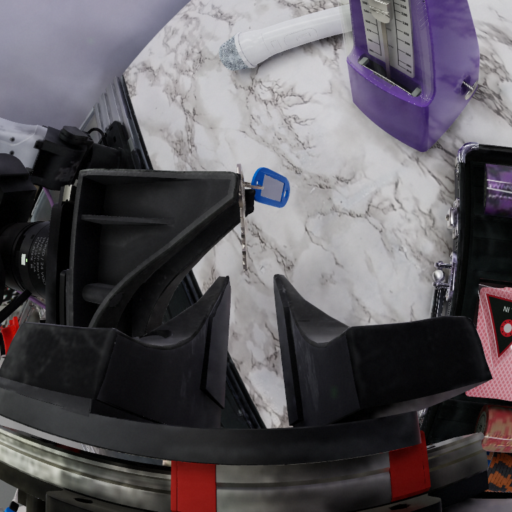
The side-to-side move that centers the gripper on the white cylinder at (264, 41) is 1.6 cm to the right.
To line the gripper up with the silver key at (243, 233), it needs to move 0.4 cm to the left.
Along where the gripper points, the separation between its tips and the white cylinder is 27.2 cm.
